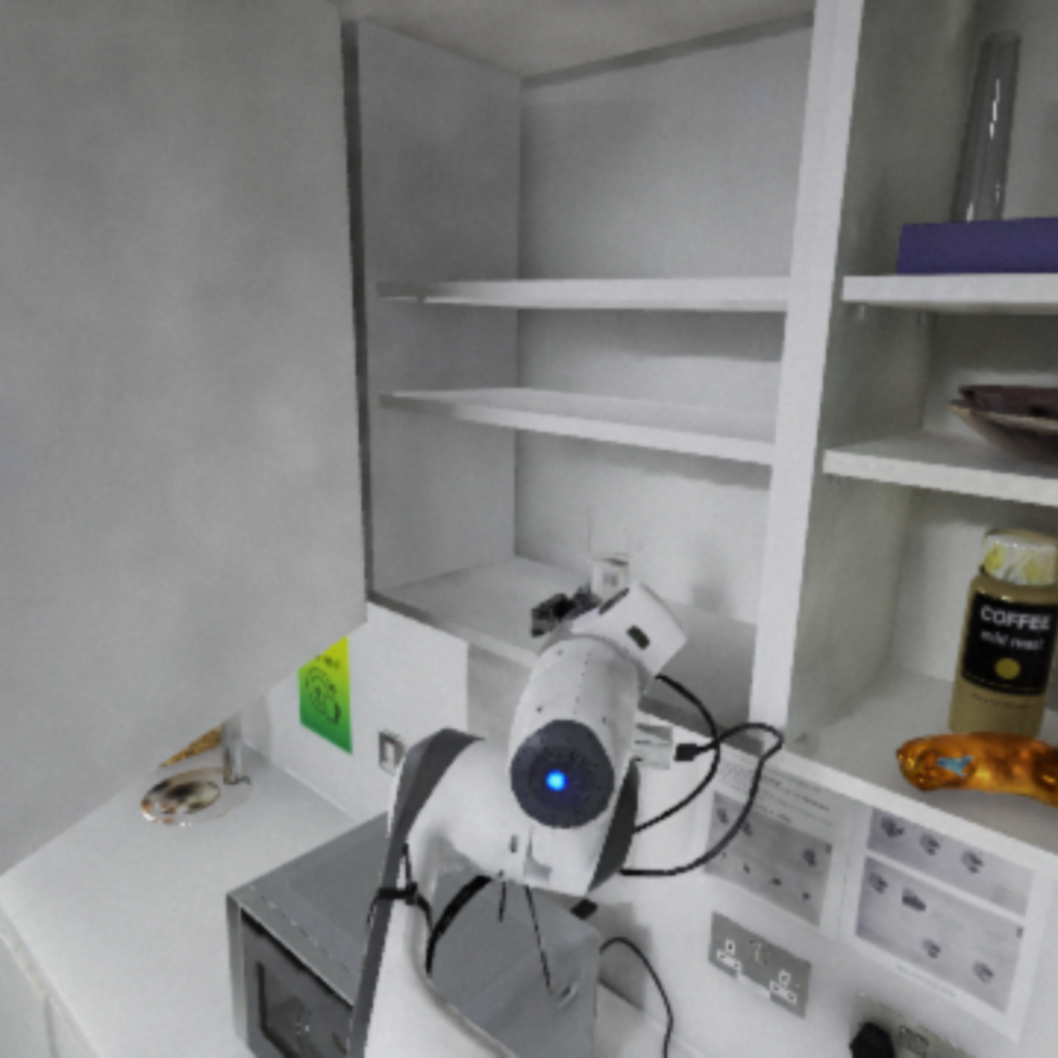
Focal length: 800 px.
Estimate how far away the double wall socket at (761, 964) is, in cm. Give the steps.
Real size ≈ 14.2 cm
Endpoints: (711, 934), (807, 992)
Apparent size = sqrt((807 - 711)^2 + (992 - 934)^2) = 112 px
Distance from the camera = focal length * real size / apparent size = 800 * 14.2 / 112 = 101.4 cm
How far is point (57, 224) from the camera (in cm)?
56.8
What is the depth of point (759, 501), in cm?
96.5
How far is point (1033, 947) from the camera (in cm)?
84.2
